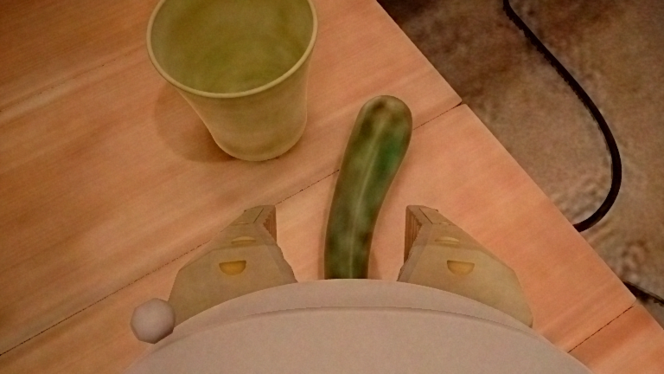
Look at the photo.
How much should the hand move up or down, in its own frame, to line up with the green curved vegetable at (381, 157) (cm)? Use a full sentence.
The up/down offset of the green curved vegetable from the tool axis, in the end effector's frame, is 2.3 cm up.
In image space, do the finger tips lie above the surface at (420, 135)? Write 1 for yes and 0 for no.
0.
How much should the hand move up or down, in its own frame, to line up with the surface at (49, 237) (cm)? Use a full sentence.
The up/down offset of the surface at (49, 237) from the tool axis, in the end effector's frame, is 2.4 cm down.
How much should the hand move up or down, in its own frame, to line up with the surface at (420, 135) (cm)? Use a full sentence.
The up/down offset of the surface at (420, 135) from the tool axis, in the end effector's frame, is 2.8 cm up.
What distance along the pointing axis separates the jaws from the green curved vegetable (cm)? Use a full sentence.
The forward offset of the green curved vegetable from the gripper's fingertips along the gripper's axis is 5.4 cm.
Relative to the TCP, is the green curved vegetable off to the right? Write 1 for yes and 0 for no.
1
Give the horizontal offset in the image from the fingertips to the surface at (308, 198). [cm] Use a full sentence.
The lateral shift required before the jaws line up with the surface at (308, 198) is 1.7 cm to the left.
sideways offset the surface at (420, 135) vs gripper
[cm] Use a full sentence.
The lateral shift required before the jaws line up with the surface at (420, 135) is 5.1 cm to the right.
